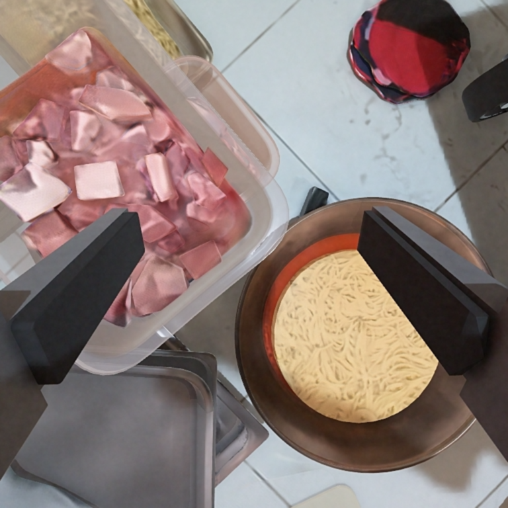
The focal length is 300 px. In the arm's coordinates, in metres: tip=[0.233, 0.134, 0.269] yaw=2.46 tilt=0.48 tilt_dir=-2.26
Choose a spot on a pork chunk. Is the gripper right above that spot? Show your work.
Pork chunk: at (204, 196)
Going straight down, the gripper lands at: (245, 247)
Error right in the picture ≈ -0.048 m
Error up in the picture ≈ 0.060 m
Picture right, in the arm's axes = (cos(yaw), sin(yaw)) = (cos(2.46), sin(2.46)) = (-0.777, 0.630)
Picture up, in the arm's axes = (-sin(yaw), cos(yaw)) = (-0.630, -0.777)
Move = error right × picture right + error up × picture up = -0.048 × (-0.777, 0.630) + 0.060 × (-0.630, -0.777) = (-0.001, -0.077) m
Target = tip + move = (0.233, 0.134) + (-0.001, -0.077) = (0.232, 0.057) m
Distance to move = √((-0.001)² + (-0.077)²) = 0.077 m
Lined up (within 0.02 m)? 0.077 ≥ 0.02, so no
